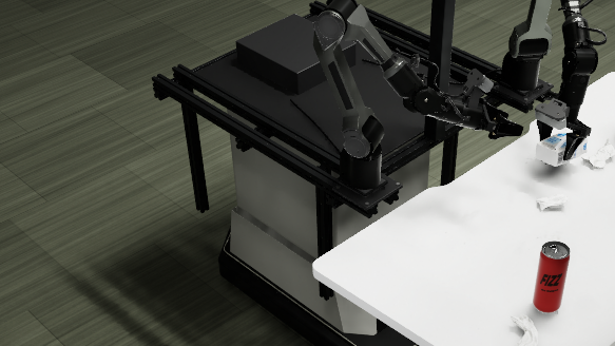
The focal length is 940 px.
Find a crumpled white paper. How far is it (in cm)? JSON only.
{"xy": [524, 321], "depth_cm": 183.8}
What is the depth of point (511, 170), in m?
2.27
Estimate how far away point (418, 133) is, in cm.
241.8
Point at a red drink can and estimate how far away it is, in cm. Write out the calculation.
Pixel: (558, 258)
Edge pixels: (545, 313), (557, 241)
Apparent size = √((557 - 545)² + (313 - 241)²) = 73 px
Real size ≈ 14.8 cm
Distance = focal length × real size / apparent size = 940 × 14.8 / 73 = 190.6 cm
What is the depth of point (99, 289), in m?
3.13
